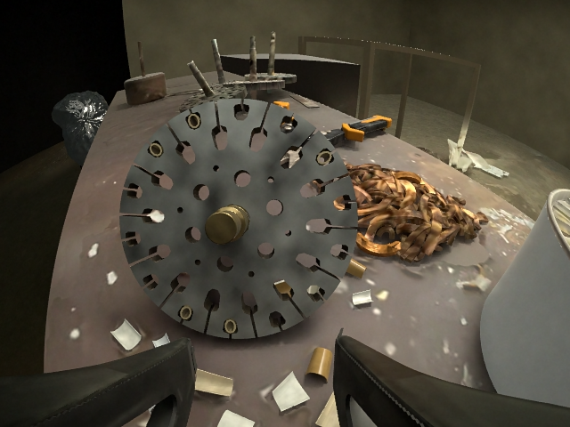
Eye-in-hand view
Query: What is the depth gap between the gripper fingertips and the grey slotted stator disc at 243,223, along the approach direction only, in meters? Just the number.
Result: 0.045
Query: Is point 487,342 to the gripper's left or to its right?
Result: right
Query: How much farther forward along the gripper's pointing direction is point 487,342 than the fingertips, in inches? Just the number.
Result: 1.6
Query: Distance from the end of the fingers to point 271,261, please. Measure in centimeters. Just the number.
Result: 6.4
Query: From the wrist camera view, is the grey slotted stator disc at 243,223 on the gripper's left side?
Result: yes
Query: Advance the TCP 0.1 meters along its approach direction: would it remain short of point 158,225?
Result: no
